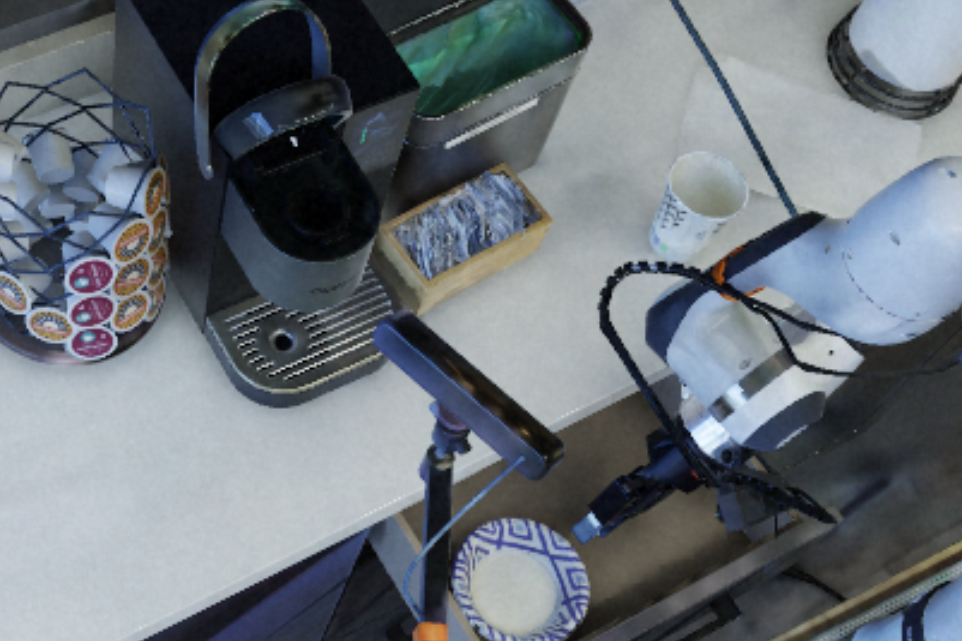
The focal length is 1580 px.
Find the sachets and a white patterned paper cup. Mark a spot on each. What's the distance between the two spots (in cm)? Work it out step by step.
Sachets: pixel (461, 226), depth: about 169.8 cm
White patterned paper cup: pixel (694, 186), depth: about 177.1 cm
Difference in the image plane: about 27.5 cm
Depth difference = 177.1 - 169.8 = 7.3 cm
Total distance = sqrt(difference in the image plane^2 + depth difference^2) = sqrt(27.5^2 + 7.3^2) = 28.5 cm
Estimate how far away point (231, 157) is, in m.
1.398
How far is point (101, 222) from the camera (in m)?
1.483
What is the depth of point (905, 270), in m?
1.208
